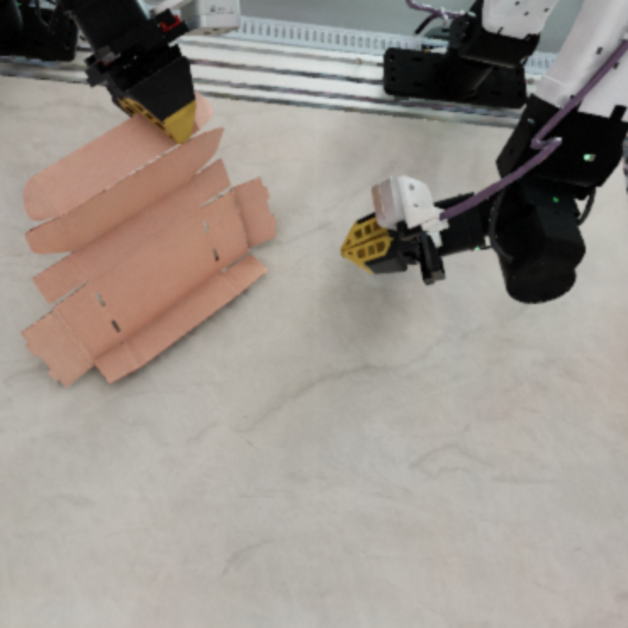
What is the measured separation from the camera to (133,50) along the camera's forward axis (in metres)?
0.465

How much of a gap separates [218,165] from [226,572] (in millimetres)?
435

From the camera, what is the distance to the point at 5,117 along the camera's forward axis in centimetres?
71.7

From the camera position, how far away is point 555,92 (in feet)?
1.720

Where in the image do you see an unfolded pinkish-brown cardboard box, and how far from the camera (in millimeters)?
[146, 289], 660 millimeters

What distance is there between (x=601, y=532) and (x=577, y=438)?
0.346 feet

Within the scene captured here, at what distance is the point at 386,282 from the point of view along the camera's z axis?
30.64 inches

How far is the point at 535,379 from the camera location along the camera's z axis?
79.0 cm

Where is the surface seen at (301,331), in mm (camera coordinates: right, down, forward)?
(-19, 20, 734)

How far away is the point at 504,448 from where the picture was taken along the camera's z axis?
29.74 inches

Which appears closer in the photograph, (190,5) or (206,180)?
(190,5)

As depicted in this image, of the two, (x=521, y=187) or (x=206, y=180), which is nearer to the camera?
(x=521, y=187)

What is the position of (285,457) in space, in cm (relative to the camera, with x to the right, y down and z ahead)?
(-3.5, 16.1, 69.0)

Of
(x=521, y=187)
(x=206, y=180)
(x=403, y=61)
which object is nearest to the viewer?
(x=521, y=187)

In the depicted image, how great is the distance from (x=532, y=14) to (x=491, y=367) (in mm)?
400

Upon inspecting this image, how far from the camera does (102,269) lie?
0.606 m

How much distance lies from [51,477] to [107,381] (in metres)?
0.117

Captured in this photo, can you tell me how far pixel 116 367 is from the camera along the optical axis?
2.150 feet
